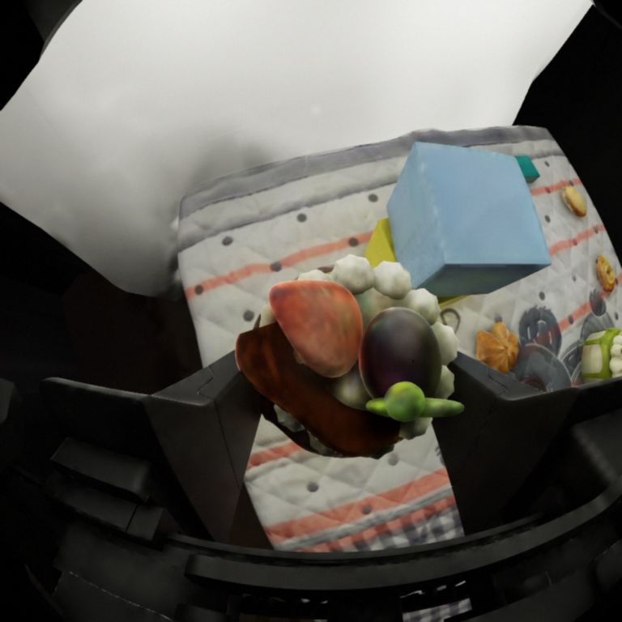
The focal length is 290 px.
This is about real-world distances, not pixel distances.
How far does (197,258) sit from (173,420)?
206mm

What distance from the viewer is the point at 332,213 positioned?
0.758ft

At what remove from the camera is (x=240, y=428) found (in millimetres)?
74

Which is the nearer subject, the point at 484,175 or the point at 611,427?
the point at 611,427

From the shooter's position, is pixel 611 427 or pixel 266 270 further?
pixel 266 270

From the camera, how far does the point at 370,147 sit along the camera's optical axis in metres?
0.244

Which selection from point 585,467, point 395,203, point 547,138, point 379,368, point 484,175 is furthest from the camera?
point 547,138

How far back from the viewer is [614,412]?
3.6cm

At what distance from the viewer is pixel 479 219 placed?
103 mm

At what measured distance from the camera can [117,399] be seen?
35 mm

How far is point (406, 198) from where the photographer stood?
13.2cm

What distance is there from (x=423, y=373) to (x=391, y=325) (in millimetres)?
13

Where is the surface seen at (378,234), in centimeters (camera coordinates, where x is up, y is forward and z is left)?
(4.8, 17.5, -4.2)

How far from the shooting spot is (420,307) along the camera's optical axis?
7.5 cm

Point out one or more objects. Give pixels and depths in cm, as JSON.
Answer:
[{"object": "light brown oval cookie", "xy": [581, 210], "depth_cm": 22.5}, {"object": "golden swirl cookie", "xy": [607, 274], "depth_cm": 20.9}, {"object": "blue cube", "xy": [461, 205], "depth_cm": 10.4}, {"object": "chocolate strawberry cake", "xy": [358, 345], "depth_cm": 7.0}, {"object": "orange flower cookie", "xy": [492, 348], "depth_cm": 20.0}]

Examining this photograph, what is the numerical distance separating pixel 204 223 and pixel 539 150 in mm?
405

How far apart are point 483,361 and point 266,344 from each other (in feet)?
0.680

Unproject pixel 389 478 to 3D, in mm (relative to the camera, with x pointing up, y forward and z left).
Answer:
(-128, 192, -60)
